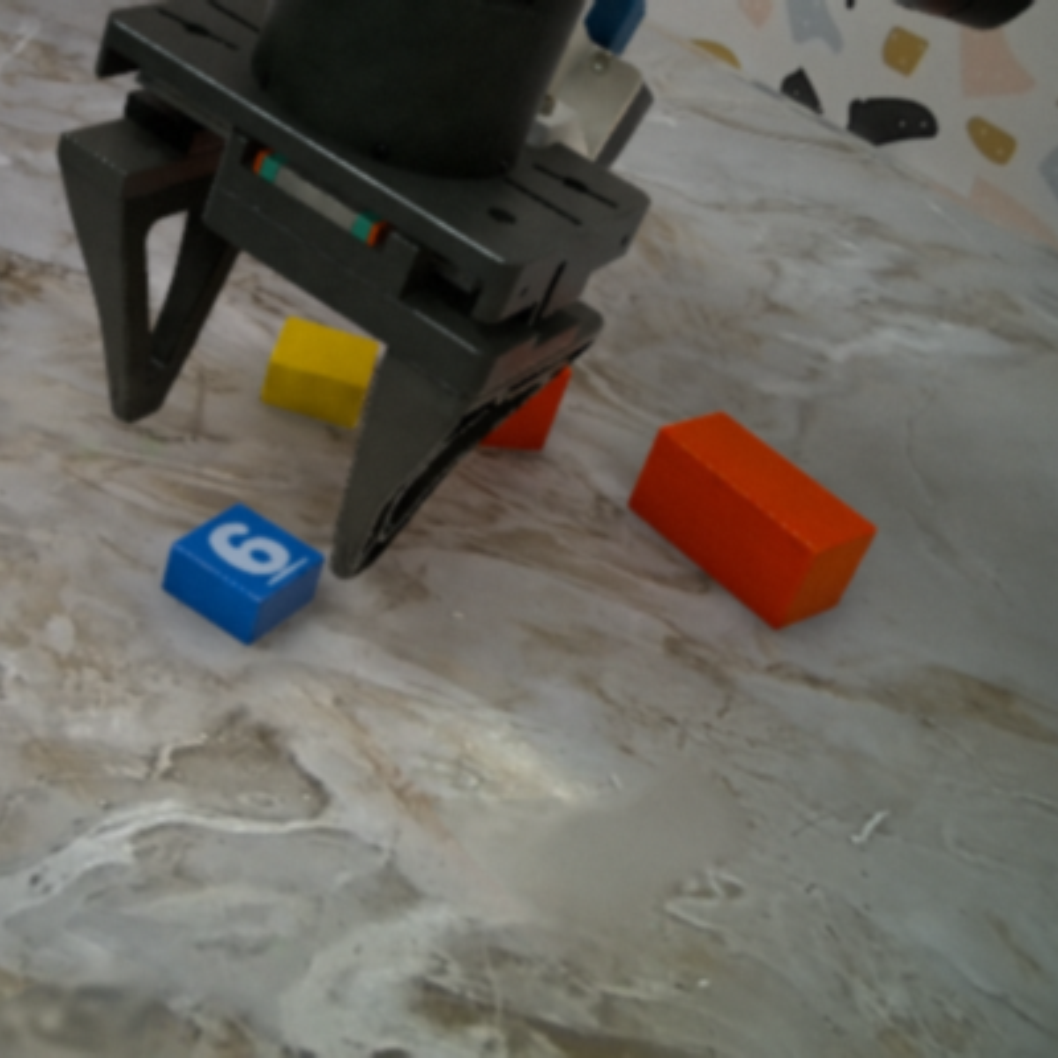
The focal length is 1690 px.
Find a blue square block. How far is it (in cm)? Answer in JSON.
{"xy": [220, 585], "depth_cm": 39.7}
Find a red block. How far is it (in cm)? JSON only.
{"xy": [784, 540], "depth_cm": 44.6}
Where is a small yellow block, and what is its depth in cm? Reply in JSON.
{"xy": [302, 366], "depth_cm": 48.0}
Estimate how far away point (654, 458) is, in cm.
47.5
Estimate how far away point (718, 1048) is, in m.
0.336
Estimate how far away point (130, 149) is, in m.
0.351
